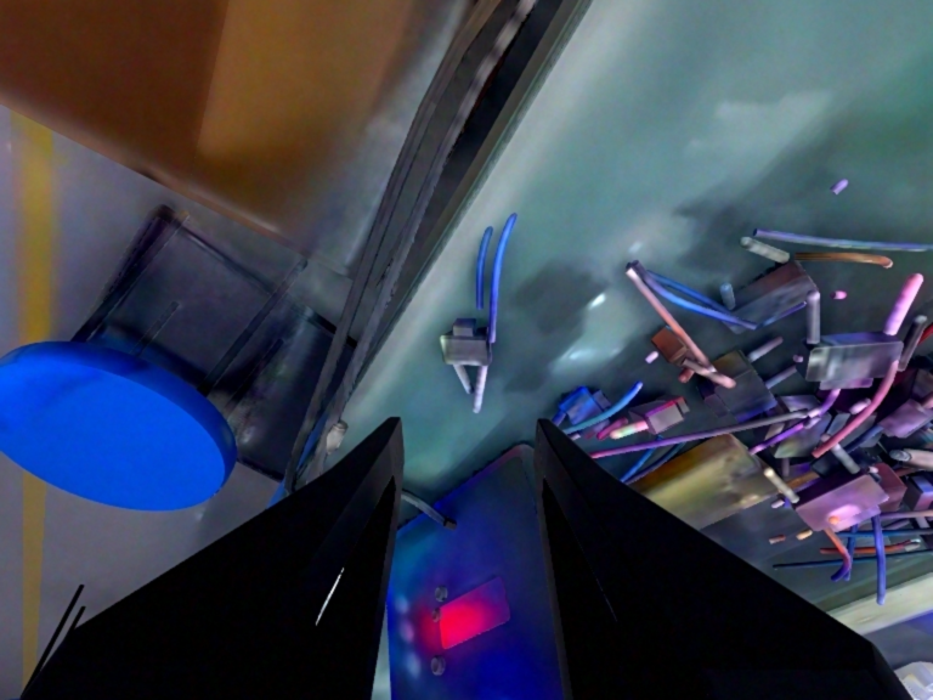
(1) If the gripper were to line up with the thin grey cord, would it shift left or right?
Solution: Left.
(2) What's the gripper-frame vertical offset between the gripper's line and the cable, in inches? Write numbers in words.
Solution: Two inches up.
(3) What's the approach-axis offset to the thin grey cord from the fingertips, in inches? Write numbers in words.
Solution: One inch.
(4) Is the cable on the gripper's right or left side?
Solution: Left.
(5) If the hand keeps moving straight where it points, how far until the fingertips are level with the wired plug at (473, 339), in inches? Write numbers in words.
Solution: Two inches.
